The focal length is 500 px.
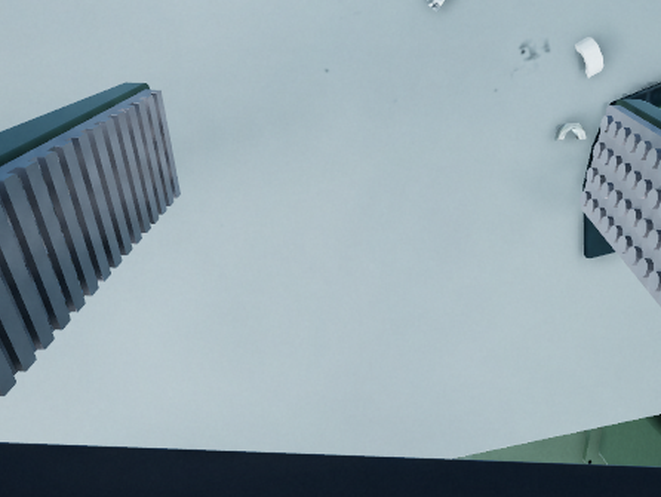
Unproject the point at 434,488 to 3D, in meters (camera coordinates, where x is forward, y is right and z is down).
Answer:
(0.023, 0.005, 0.012)

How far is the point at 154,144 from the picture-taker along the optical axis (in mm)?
102

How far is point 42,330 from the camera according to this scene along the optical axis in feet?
0.220

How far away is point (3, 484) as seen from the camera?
2.4 cm

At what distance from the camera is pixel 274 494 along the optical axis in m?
0.023

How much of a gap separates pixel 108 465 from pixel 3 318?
0.045m

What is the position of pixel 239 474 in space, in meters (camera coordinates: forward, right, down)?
(0.024, -0.004, 0.011)

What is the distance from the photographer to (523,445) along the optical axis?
0.772 m

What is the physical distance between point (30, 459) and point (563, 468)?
0.027 metres

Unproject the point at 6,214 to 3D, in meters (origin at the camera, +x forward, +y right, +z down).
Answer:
(0.063, -0.038, -0.004)

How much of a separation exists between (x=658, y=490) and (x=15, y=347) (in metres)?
0.067

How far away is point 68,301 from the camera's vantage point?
74mm

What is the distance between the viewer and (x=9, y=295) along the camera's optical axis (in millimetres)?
63

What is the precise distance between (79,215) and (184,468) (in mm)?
62

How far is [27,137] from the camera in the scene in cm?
7.2

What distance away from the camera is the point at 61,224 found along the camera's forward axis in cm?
7.3
